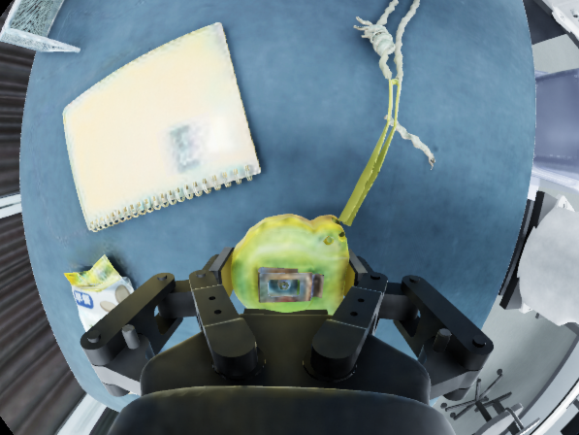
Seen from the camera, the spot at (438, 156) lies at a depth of 20.1 cm.
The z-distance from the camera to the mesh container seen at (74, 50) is 15.8 cm.
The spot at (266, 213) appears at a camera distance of 21.5 cm.
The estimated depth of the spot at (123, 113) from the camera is 18.1 cm.
